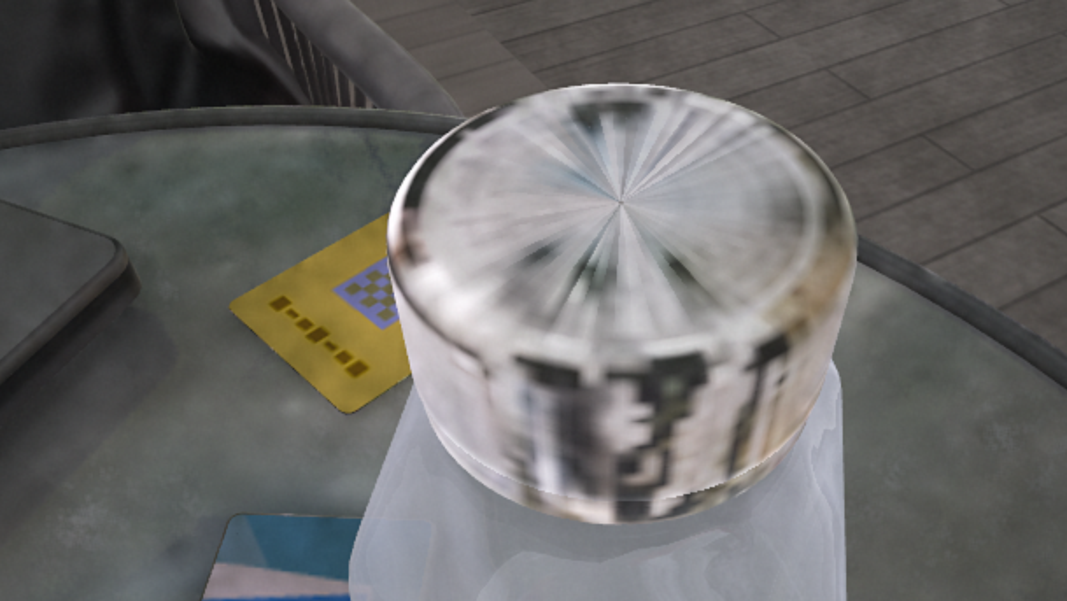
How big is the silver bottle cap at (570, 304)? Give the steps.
Physical span ≈ 3.2 cm
Edge pixels: (395, 304), (846, 304)
Apparent span = 846 - 395 = 451 px
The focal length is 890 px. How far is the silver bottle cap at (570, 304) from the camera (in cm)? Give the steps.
Distance = focal length × physical span / apparent span = 890 × 3.2 / 451 = 6.3 cm
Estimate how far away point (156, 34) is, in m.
0.527
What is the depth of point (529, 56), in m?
1.863
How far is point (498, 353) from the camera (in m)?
0.060
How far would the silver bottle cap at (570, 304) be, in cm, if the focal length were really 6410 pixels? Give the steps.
Distance = focal length × physical span / apparent span = 6410 × 3.2 / 451 = 45.5 cm
